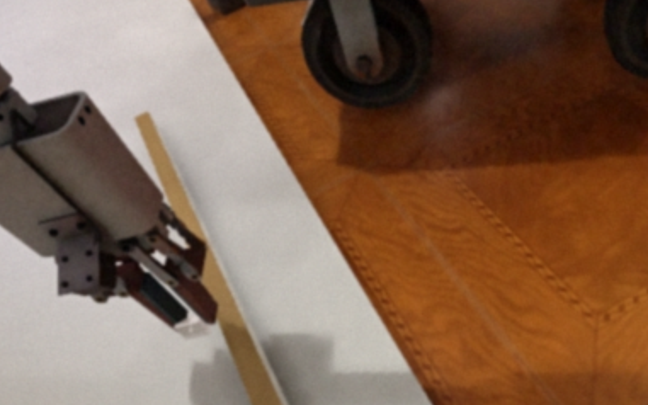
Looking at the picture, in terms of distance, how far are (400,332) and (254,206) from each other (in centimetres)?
24.6

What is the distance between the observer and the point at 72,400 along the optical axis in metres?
0.481

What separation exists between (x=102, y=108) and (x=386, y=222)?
56.4 cm

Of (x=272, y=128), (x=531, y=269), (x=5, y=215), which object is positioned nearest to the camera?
(x=5, y=215)

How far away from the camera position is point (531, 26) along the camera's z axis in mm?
754

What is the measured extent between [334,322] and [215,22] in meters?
0.804

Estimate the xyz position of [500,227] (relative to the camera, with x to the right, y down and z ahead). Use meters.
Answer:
(0.190, 0.026, 0.497)

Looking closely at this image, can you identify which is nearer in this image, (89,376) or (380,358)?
(380,358)

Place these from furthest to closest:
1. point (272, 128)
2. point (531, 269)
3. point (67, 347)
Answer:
1. point (272, 128)
2. point (67, 347)
3. point (531, 269)

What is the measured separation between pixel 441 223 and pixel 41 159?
0.364 m

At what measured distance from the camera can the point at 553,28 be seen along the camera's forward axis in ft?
2.408

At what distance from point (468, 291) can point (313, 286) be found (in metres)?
0.153

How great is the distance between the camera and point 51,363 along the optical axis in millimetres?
522

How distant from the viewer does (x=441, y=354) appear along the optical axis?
1.369 ft

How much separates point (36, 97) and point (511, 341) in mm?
921

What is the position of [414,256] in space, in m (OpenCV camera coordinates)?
(0.097, 0.057, 0.505)

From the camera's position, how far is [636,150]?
1.688ft

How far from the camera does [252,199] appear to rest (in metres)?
0.612

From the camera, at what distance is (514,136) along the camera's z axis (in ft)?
1.930

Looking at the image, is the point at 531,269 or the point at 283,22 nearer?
the point at 531,269

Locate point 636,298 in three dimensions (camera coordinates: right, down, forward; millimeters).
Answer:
(281, 86, 394)

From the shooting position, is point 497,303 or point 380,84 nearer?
point 497,303

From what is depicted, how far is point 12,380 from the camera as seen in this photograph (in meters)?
0.521
